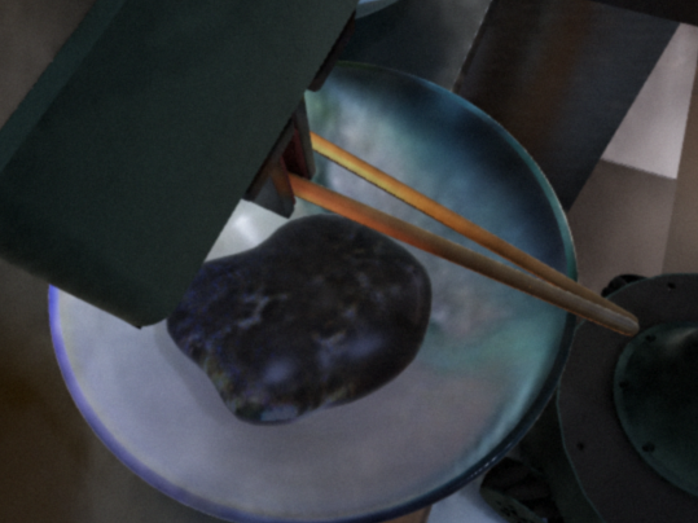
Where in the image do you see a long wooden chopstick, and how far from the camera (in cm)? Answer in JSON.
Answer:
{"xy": [330, 203], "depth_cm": 22.4}

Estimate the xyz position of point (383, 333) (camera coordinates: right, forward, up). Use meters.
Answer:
(0.015, 0.265, -0.032)

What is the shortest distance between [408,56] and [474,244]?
0.19 meters

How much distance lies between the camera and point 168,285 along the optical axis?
130 mm

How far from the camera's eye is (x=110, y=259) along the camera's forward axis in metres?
0.10

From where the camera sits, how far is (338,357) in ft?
0.84

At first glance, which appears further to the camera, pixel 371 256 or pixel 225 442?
pixel 371 256

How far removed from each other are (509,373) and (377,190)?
0.429 ft

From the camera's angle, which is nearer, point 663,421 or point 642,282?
point 663,421

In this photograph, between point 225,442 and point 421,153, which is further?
point 421,153

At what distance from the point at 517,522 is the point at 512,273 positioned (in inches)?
34.63

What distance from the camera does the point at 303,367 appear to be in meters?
0.25

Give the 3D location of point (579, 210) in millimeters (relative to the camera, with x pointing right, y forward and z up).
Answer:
(495, 1311, 110)

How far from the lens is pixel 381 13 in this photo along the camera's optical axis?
1.489 ft

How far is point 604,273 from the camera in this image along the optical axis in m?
1.24

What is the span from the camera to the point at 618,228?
1290 mm

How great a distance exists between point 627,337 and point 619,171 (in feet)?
1.94

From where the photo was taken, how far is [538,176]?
11.26 inches
